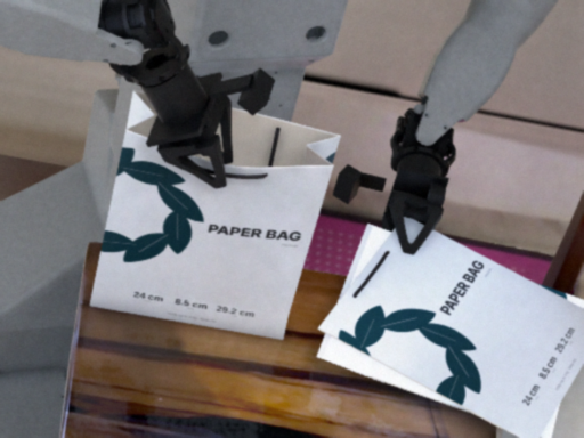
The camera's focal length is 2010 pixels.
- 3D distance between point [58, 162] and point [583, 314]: 146cm
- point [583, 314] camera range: 251cm
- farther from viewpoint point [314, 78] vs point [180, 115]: Point [314, 78]
